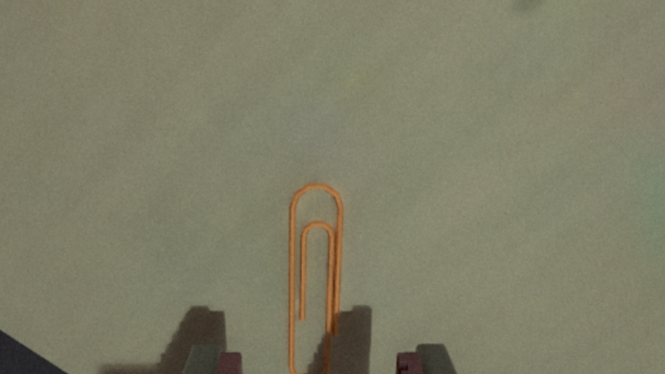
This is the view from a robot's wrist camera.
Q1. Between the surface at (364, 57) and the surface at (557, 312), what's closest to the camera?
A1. The surface at (364, 57).

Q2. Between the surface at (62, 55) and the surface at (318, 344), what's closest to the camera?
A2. The surface at (62, 55).

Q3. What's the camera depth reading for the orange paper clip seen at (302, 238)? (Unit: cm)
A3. 13.5 cm.

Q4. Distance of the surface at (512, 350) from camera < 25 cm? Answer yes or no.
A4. Yes.

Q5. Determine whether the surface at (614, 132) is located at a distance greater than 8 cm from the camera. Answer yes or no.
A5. Yes.

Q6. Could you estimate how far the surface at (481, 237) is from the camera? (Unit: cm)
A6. 13.9 cm.

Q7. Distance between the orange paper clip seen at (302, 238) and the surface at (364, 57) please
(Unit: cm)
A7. 3.7 cm.

